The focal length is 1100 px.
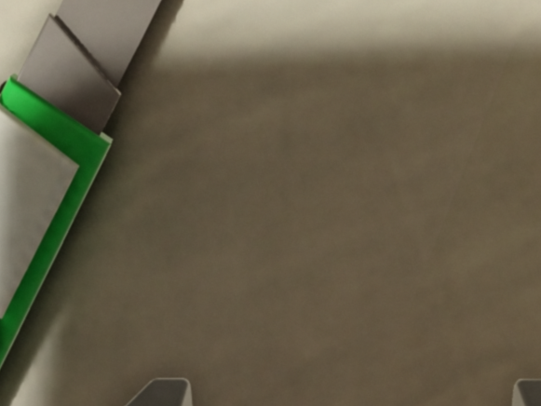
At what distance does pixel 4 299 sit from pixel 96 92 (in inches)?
1.12

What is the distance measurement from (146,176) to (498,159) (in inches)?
1.91

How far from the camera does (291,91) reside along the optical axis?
148mm

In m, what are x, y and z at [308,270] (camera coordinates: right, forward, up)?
(0.005, 0.153, -0.009)

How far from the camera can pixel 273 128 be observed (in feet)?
0.49

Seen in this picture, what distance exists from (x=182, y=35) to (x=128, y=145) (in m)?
0.02

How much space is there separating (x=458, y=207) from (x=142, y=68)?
4.7 centimetres

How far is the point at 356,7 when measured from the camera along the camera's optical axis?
0.480 ft

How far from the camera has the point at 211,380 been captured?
0.15m

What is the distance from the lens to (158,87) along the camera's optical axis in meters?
0.15

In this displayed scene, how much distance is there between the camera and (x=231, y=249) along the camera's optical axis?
0.496 feet

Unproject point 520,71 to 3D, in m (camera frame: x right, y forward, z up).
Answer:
(0.034, 0.150, 0.018)

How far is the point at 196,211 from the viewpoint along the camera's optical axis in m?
0.15

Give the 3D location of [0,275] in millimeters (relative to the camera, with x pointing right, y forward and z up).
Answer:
(-34, 139, -9)

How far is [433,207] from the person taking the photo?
0.15 m

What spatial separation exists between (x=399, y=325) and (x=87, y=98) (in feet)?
0.18

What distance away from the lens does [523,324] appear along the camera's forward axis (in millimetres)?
158
